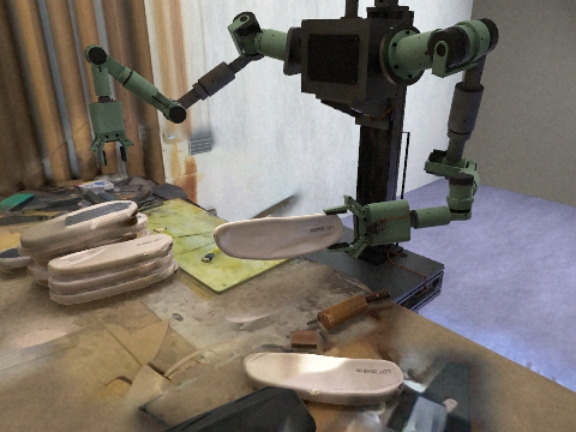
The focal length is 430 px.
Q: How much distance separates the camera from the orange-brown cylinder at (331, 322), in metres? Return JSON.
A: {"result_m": 0.85}
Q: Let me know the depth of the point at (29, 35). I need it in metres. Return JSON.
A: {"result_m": 1.56}
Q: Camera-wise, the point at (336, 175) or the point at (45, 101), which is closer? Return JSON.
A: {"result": "point at (45, 101)"}
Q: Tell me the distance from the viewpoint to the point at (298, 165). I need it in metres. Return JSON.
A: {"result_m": 2.64}
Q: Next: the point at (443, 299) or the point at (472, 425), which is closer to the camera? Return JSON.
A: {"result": "point at (472, 425)"}
